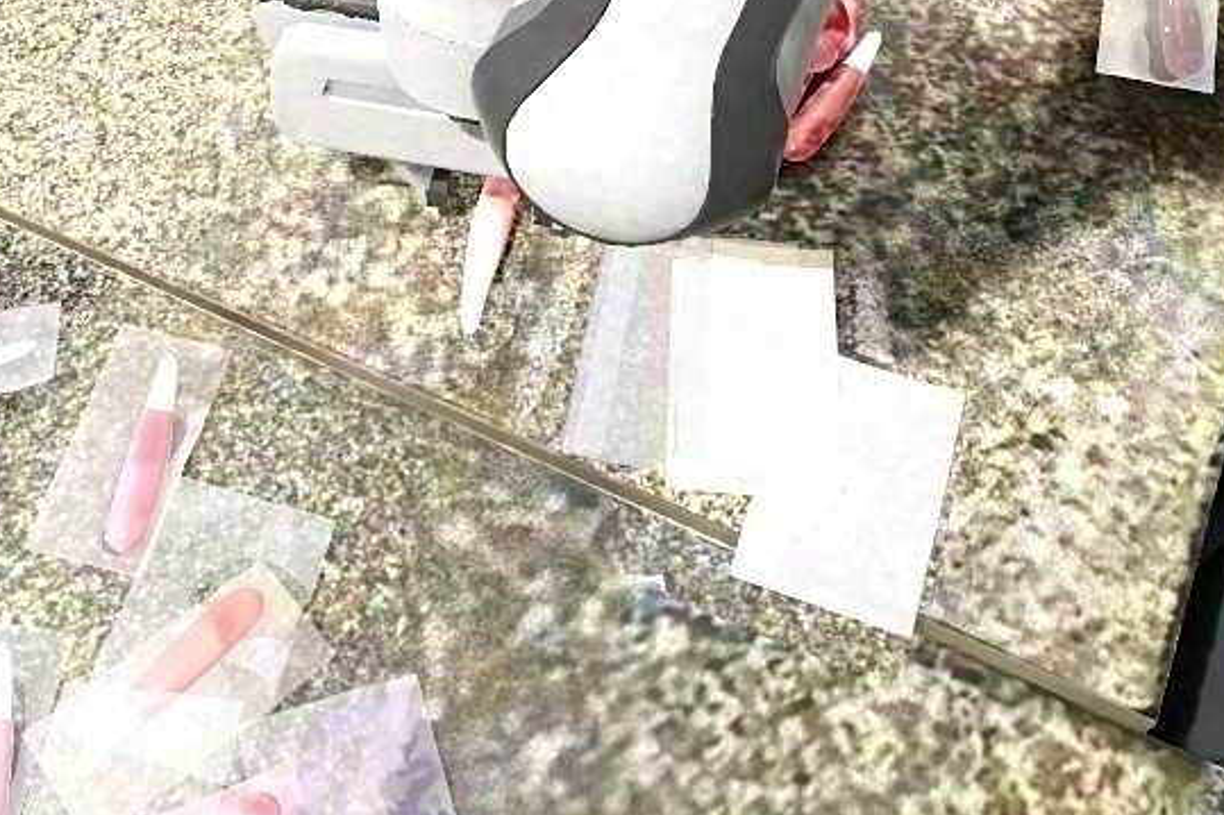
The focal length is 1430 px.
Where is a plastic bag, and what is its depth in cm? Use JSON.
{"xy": [761, 382], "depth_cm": 64.5}
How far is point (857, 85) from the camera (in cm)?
74.2
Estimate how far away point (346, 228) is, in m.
0.725
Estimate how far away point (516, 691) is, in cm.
58.8
